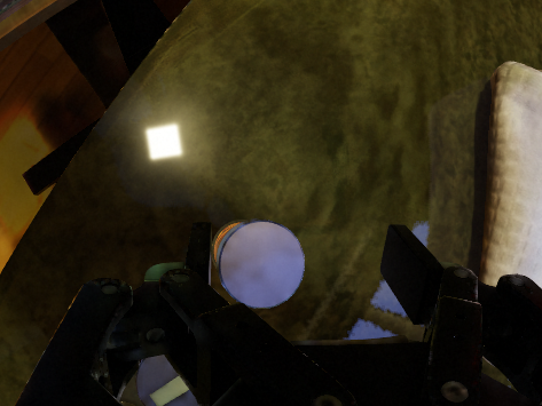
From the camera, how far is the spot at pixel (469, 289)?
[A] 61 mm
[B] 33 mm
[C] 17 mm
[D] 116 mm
D
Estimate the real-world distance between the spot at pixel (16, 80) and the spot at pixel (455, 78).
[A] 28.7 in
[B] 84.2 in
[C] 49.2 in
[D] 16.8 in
C
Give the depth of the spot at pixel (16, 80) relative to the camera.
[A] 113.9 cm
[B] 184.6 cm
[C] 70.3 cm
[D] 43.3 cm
A
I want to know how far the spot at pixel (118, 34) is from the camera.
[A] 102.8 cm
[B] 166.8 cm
A
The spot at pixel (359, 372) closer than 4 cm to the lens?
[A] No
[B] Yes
A
